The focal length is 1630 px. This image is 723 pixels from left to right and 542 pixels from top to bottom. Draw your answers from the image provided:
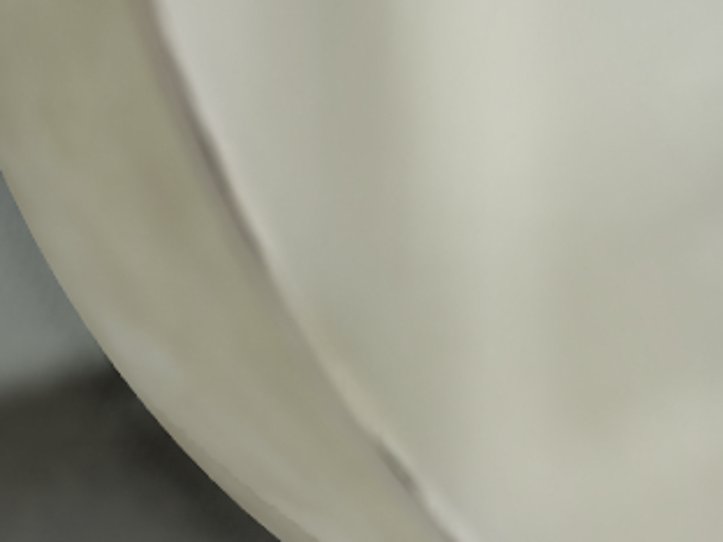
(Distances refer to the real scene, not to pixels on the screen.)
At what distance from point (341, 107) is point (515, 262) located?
3.1 cm

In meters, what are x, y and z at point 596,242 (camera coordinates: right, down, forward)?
(0.031, -0.004, 0.216)

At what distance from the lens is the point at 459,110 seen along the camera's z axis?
0.207 m

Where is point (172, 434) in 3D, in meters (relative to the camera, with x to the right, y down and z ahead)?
(-0.033, 0.029, 0.296)

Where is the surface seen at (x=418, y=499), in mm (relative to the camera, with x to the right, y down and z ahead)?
(7, 28, 206)

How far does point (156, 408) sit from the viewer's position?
29.0 centimetres

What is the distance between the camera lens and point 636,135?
21.9cm

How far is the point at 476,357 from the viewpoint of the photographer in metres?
0.208

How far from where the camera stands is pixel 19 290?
292 mm

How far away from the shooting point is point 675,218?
22.2 centimetres

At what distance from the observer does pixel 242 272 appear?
0.203m

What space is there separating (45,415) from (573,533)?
0.115m

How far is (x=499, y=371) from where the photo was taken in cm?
21.0

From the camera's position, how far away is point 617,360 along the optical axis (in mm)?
218
